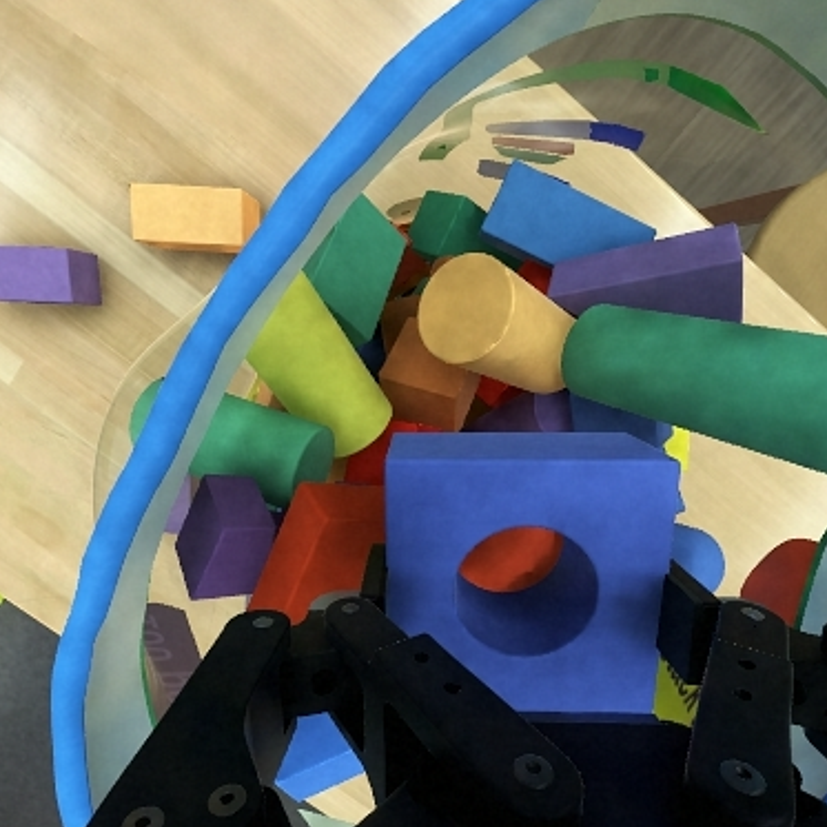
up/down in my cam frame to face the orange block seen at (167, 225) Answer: Up.
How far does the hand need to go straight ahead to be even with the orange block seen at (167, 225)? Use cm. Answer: 20.5 centimetres.
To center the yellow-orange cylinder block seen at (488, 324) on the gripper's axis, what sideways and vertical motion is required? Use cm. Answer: Left: 0.6 centimetres, up: 7.5 centimetres.
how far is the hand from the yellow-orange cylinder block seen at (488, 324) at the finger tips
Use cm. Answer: 7.8 centimetres.
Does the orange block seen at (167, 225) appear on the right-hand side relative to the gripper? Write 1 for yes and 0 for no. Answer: 0
